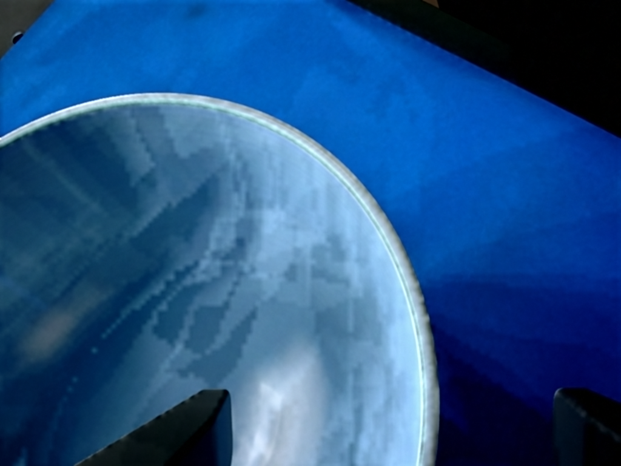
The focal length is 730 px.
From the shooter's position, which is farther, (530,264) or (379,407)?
(530,264)

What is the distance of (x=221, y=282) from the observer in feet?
0.729

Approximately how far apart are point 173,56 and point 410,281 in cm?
17.3

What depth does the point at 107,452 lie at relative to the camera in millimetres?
80

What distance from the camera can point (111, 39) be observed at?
294mm

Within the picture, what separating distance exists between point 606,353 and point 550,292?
22 millimetres

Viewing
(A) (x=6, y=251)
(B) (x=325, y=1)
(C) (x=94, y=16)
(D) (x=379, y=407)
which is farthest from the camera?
(C) (x=94, y=16)

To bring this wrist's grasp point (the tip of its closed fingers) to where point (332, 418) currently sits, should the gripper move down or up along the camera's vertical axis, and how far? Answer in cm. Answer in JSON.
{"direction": "down", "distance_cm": 2.3}

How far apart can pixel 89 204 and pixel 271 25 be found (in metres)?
0.107

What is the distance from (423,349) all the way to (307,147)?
0.171 ft

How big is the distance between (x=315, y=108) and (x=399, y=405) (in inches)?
4.66

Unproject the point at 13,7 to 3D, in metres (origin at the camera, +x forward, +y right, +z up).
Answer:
(0.319, -0.130, 0.098)

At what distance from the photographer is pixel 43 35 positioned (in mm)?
304

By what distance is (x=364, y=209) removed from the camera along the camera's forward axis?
0.153 m

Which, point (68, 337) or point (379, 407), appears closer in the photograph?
point (379, 407)

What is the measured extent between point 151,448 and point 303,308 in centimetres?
13.0

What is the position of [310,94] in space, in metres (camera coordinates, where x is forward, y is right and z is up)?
(0.259, 0.000, 0.049)

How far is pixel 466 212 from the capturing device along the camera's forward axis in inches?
8.88

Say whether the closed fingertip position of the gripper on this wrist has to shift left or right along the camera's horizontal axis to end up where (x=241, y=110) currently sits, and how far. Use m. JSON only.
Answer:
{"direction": "left", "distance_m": 0.028}

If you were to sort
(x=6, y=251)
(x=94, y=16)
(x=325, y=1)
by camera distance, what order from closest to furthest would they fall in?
1. (x=6, y=251)
2. (x=325, y=1)
3. (x=94, y=16)

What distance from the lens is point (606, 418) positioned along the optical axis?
0.090 meters

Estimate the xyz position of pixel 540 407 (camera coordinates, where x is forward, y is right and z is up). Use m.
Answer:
(0.199, 0.063, -0.047)

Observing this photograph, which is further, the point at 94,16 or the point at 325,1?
the point at 94,16

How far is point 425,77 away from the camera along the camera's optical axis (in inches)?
9.74

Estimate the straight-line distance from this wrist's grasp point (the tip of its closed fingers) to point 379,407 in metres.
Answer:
0.080

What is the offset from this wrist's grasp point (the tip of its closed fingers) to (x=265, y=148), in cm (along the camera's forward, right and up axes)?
(6.9, -2.3, 4.9)

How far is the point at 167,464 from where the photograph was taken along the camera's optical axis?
3.02 inches
